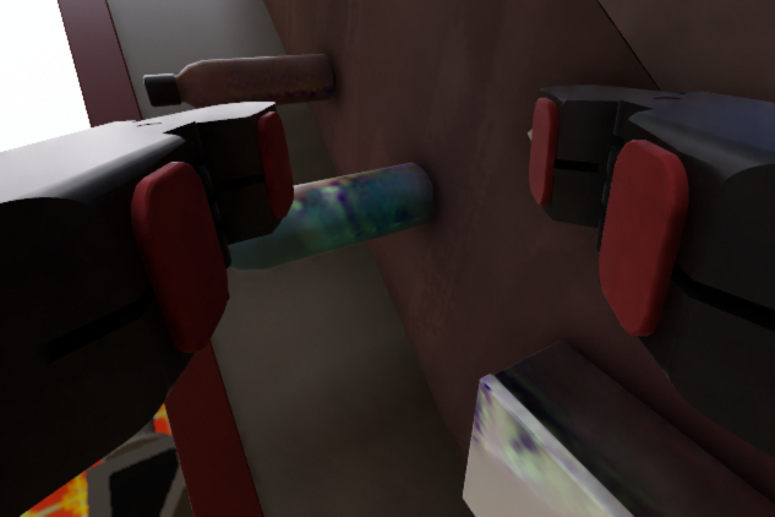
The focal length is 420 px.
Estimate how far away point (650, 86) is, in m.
0.147
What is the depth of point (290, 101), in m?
0.369
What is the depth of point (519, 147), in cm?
20.8
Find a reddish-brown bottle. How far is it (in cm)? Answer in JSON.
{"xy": [212, 85], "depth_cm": 32.6}
